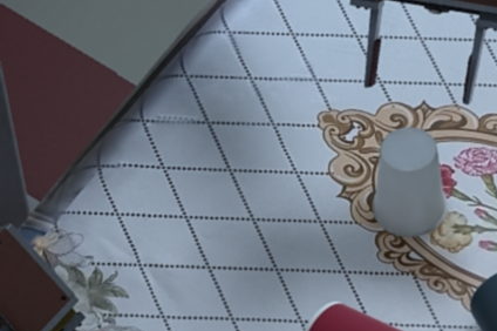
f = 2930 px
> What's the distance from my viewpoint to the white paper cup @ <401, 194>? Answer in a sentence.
The camera is 2.70m from the white paper cup @ <401, 194>.
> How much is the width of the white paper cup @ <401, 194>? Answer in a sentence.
I'd estimate 0.06m.
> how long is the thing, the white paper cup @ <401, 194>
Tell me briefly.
Around 0.11m, longest side.
